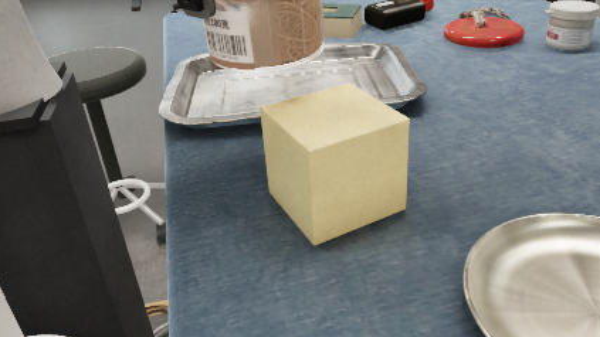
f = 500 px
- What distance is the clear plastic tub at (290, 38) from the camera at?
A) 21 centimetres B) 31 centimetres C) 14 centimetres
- B) 31 centimetres
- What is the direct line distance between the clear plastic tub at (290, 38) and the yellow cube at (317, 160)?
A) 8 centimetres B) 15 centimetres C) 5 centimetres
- A) 8 centimetres
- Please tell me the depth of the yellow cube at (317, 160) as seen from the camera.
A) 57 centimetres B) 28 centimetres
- B) 28 centimetres
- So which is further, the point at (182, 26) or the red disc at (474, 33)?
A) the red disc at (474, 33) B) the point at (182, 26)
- B) the point at (182, 26)
